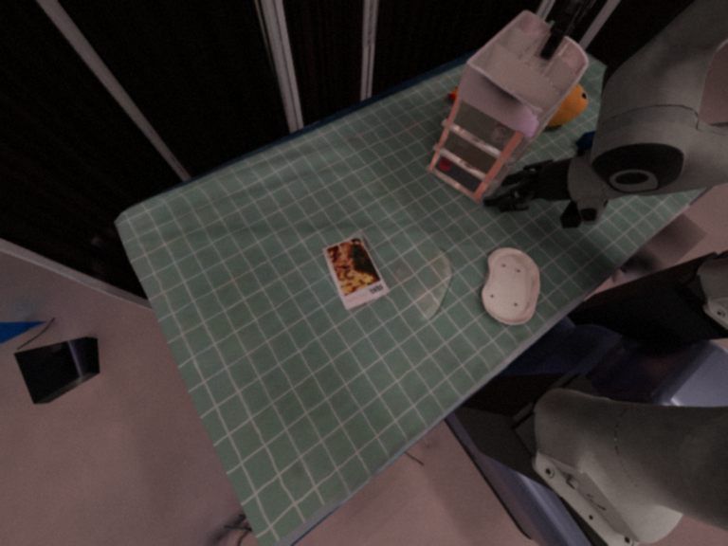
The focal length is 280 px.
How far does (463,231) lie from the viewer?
608 millimetres

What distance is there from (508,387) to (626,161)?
484mm

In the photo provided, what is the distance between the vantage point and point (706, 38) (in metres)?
0.29

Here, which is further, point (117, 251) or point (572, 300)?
point (117, 251)

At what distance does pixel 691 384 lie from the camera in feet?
1.59

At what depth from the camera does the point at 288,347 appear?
1.636ft

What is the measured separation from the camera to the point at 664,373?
51.6 cm

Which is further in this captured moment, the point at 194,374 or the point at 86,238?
the point at 86,238

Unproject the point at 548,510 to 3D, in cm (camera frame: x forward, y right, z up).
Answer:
(71.0, 47.6, -61.3)

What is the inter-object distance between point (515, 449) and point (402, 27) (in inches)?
57.59

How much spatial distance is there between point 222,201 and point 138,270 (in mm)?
209

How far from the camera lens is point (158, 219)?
0.58 metres

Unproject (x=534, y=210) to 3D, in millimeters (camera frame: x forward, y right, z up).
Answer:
(639, 395, 144)

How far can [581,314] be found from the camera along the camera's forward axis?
2.797 feet

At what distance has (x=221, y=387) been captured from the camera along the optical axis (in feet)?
1.54

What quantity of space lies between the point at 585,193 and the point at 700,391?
0.40m

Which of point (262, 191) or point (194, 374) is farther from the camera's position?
point (262, 191)
